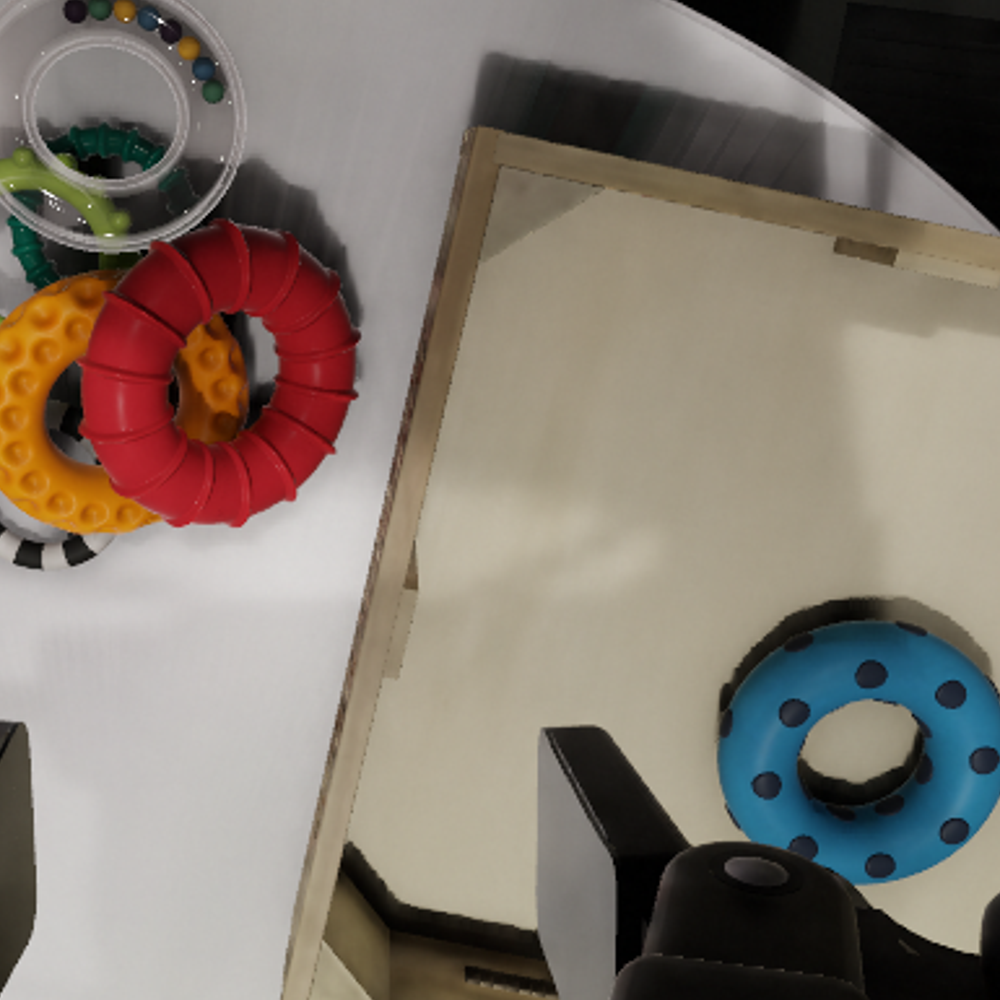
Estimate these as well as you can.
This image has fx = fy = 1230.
Q: Along the approach direction, how far is the red ring near <128, 349> past the fingertips?
A: Something like 8.8 in.
Q: Is the clear ring near <94, 206> positioned less than 20 in from the arm's fingertips?
A: yep
Q: Need the left-right offset of the red ring near <128, 349> wrt the fingertips.
A: Roughly 2.2 in to the left.
Q: Give the lateral move that would center the gripper on the spot at <193, 816>.
A: It comes to 2.0 in to the left.
